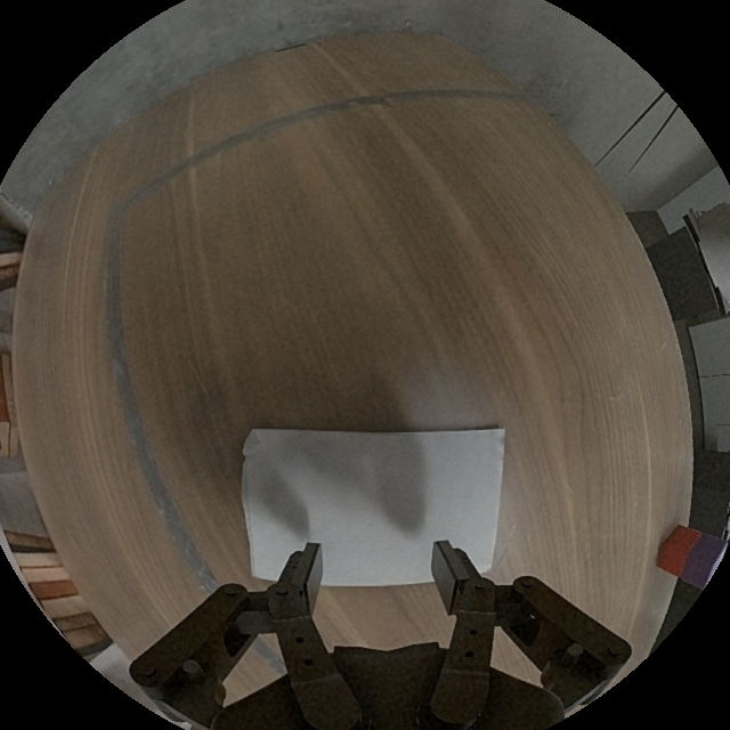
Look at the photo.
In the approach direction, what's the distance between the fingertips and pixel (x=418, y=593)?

0.025 m

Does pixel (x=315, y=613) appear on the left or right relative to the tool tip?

Left

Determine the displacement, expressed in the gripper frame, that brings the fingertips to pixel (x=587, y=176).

Right by 0.222 m, then up by 0.295 m, then forward by 0.034 m

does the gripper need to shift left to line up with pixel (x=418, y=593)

No

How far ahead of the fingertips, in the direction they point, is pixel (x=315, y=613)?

0.024 m

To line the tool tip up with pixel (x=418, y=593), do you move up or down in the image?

Down

